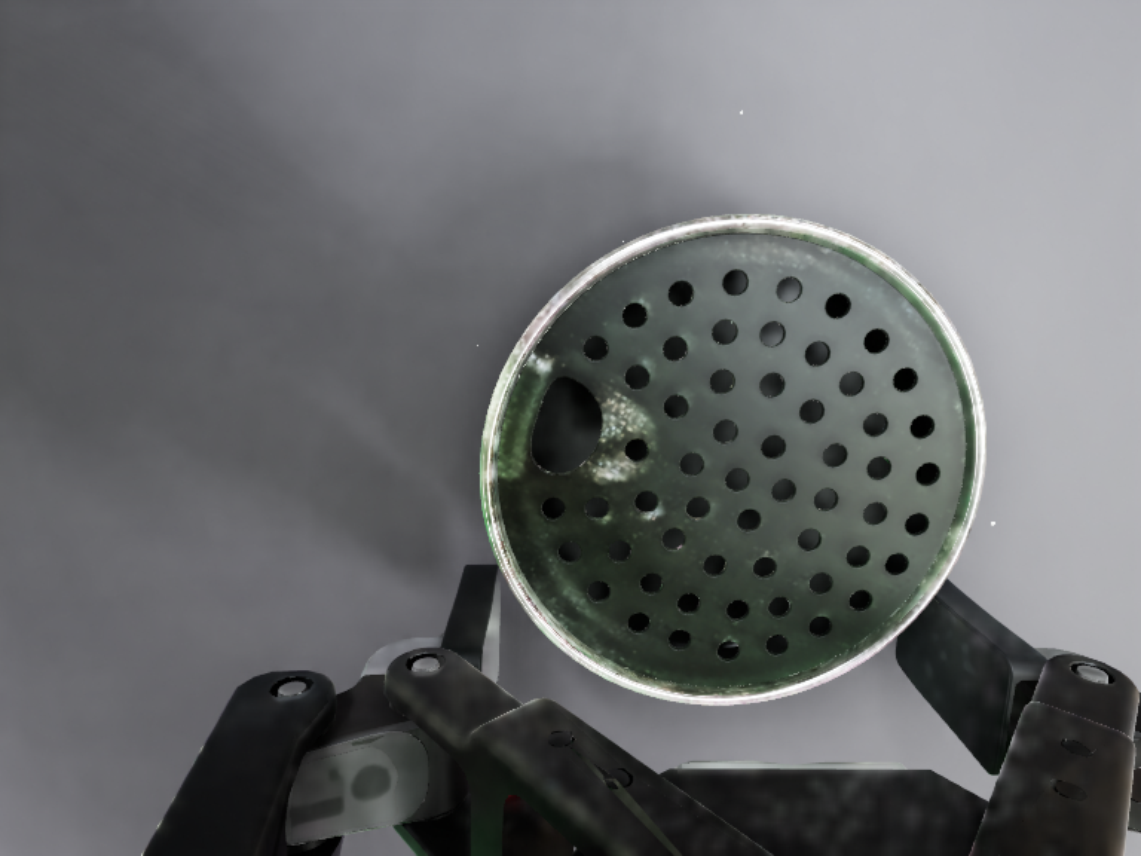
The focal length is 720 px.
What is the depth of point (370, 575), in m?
0.167
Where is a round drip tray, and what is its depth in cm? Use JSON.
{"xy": [731, 222], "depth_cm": 11.6}
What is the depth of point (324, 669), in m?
0.173
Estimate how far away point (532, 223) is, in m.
0.151
